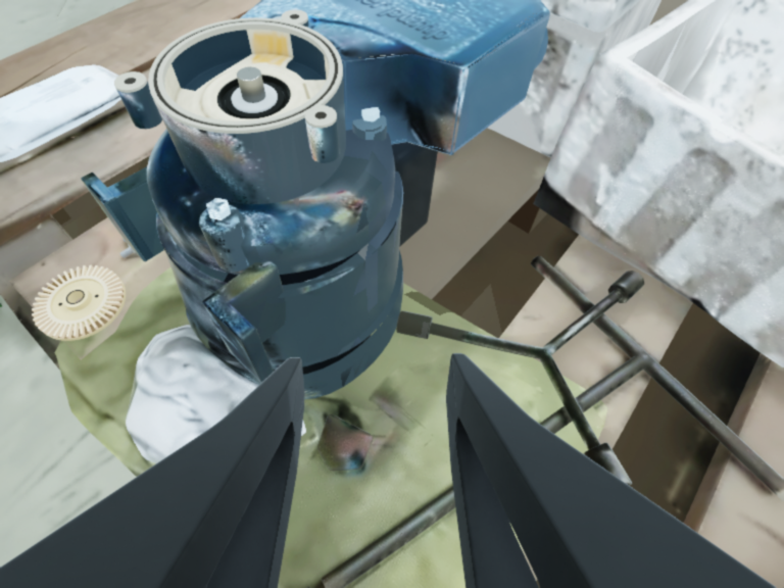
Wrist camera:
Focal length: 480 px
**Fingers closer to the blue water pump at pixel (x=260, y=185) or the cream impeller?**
blue water pump

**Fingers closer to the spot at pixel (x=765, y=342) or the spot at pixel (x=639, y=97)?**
spot at pixel (x=639, y=97)

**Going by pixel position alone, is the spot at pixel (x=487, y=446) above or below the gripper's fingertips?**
below

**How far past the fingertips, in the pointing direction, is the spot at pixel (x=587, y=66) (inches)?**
12.3

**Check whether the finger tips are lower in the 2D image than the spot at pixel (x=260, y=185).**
yes

